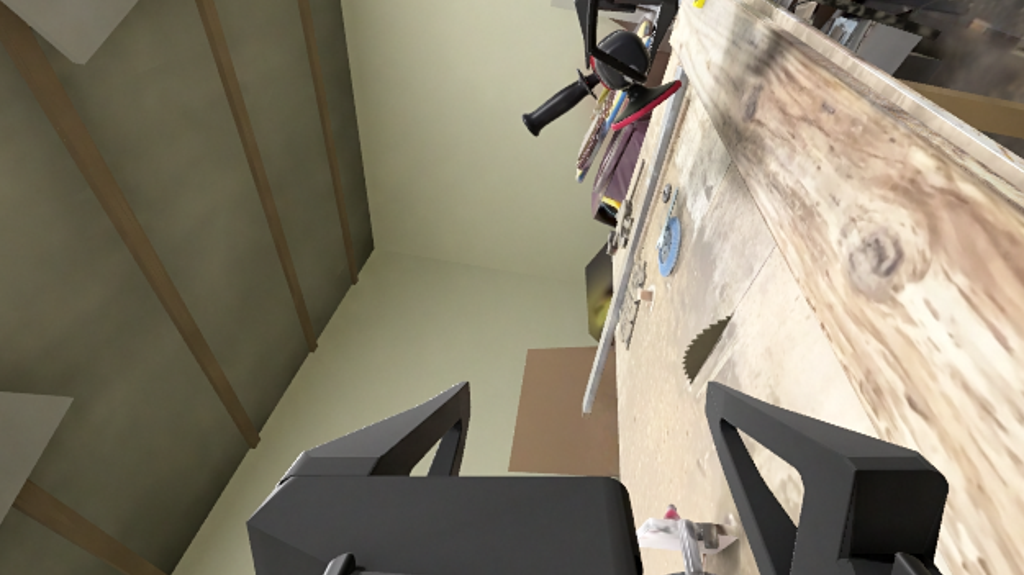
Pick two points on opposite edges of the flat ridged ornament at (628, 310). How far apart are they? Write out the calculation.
True size ≈ 21.0 cm
Edges: (621, 342), (642, 258)
Apparent size = √((642 − 621)² + (342 − 258)²) = 87 px
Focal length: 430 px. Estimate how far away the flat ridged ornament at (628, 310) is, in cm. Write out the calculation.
Depth = focal length × true size / apparent size = 430 × 21.0 / 87 = 103.8 cm
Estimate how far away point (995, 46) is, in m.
1.207
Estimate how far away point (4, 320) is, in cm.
127.4
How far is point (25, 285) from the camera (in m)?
1.313
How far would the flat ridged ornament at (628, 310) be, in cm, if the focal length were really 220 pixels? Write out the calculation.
Depth = focal length × true size / apparent size = 220 × 21.0 / 87 = 53.1 cm
